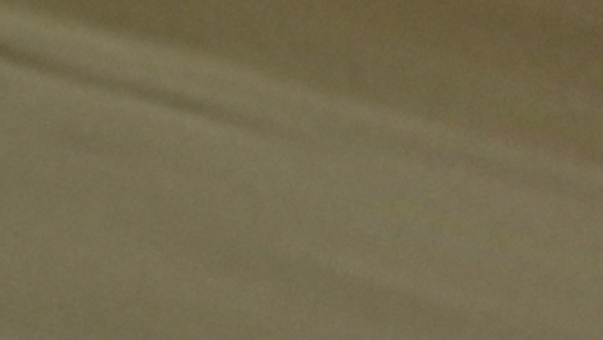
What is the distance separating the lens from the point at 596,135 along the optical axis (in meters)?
0.294

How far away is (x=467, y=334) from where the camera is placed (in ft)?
0.916

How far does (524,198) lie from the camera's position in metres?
0.290

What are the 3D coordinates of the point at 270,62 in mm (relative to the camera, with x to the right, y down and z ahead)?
(-6, -21, 311)

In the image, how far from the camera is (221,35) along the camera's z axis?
31.5 cm

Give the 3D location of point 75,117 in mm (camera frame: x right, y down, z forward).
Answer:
(-43, -10, 311)

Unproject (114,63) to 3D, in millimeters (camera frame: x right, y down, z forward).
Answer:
(-36, -21, 315)

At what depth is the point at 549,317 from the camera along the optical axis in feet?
0.915

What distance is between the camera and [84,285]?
29.4 cm

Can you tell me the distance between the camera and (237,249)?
0.961ft

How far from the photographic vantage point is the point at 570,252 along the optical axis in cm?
28.4

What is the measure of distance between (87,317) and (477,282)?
70 mm

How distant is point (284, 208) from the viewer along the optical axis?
0.296m
